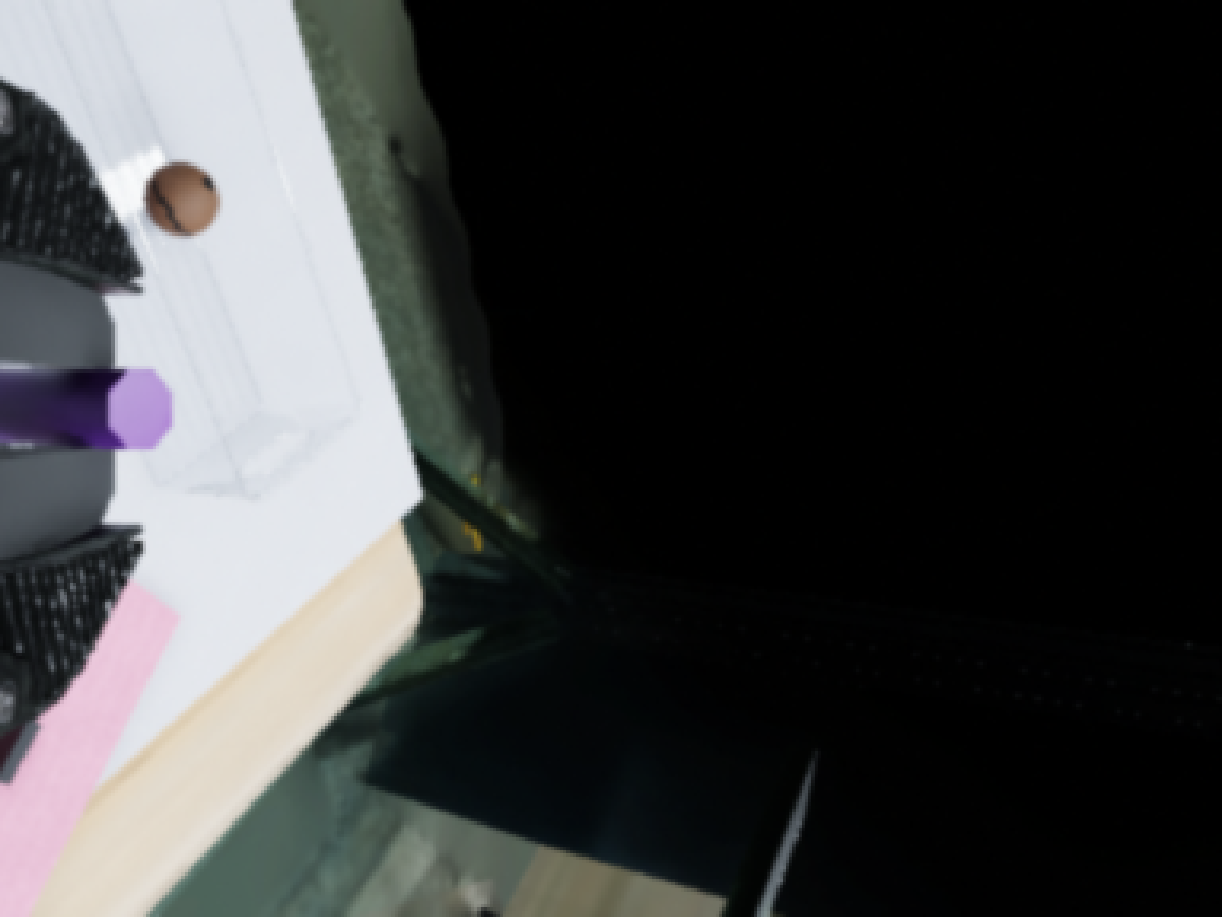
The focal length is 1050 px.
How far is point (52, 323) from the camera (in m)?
0.164
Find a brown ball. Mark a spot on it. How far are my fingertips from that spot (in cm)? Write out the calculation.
Where the fingertips would meet: at (90, 407), depth ≈ 19.4 cm
Brown ball: at (198, 205), depth ≈ 51.8 cm
Forward = object depth - fingertip depth = 51.8 - 19.4 = 32.4 cm
Right of the fingertips ≈ -7.0 cm
Down from the fingertips ≈ -11.5 cm
Total distance = √(forward² + right² + down²) = √(32.4² + (-7.0)² + (-11.5)²) = 35.1 cm
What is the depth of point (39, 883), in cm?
48.9
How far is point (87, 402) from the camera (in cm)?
18.0
